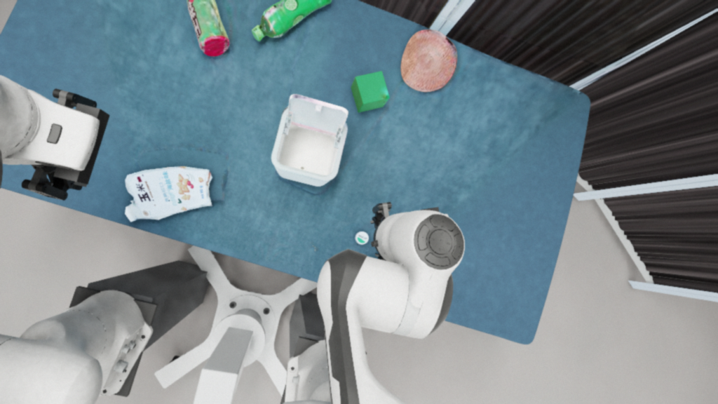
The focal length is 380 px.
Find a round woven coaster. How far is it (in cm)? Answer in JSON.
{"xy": [422, 51], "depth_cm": 103.2}
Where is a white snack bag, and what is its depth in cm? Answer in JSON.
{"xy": [166, 195], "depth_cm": 86.6}
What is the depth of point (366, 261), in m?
0.519
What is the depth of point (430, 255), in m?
0.477
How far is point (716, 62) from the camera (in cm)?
100.4
